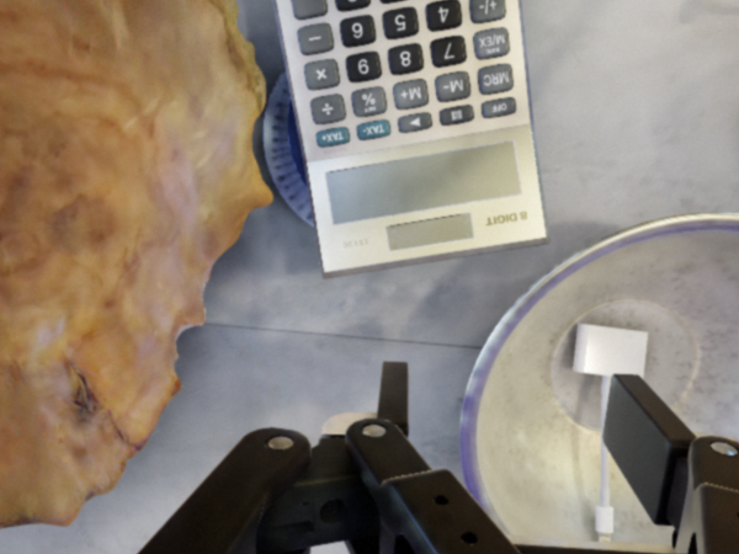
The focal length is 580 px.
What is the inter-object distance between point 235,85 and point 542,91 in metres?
0.149

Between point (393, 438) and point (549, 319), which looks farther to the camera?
point (549, 319)

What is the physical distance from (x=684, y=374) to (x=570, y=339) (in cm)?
6.9

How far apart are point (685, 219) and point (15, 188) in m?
0.320

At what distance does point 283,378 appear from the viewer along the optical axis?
0.340 metres

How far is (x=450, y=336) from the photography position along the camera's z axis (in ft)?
1.075

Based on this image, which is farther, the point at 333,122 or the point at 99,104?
the point at 99,104

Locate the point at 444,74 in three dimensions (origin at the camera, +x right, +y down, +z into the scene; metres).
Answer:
(0.031, -0.085, 0.247)

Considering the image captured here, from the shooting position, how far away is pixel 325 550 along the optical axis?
14.56 inches

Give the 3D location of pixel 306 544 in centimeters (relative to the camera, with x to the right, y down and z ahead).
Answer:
(-1.2, 5.2, 11.3)

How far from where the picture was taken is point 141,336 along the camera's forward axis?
0.310m

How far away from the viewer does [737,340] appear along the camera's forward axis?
308 mm

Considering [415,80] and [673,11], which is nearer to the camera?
[415,80]

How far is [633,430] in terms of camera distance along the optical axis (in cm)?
14.1

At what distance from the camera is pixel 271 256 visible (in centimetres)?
32.1

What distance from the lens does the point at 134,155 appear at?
0.300 m

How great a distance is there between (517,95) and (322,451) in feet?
0.606
